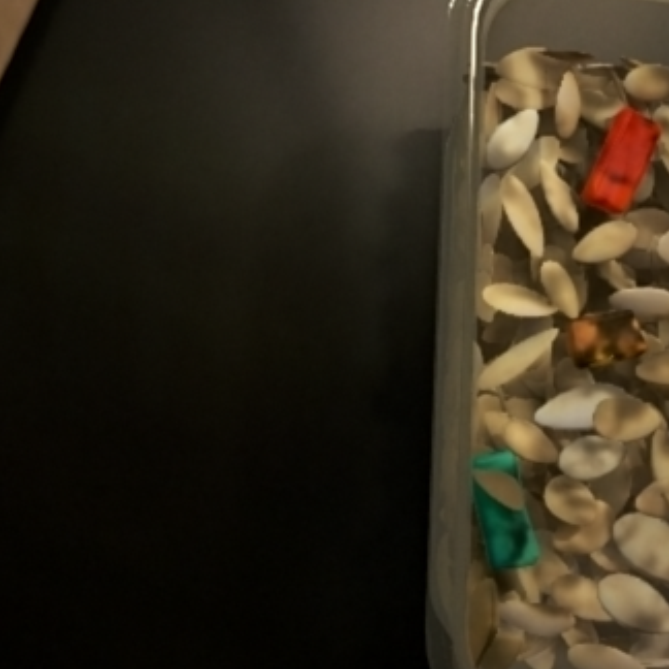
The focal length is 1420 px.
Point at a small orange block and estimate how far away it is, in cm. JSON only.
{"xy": [614, 337], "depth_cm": 33.2}
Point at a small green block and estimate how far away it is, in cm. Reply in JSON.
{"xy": [513, 529], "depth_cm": 32.0}
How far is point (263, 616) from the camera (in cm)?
34.6
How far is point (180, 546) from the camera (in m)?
0.344
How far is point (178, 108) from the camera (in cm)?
35.8
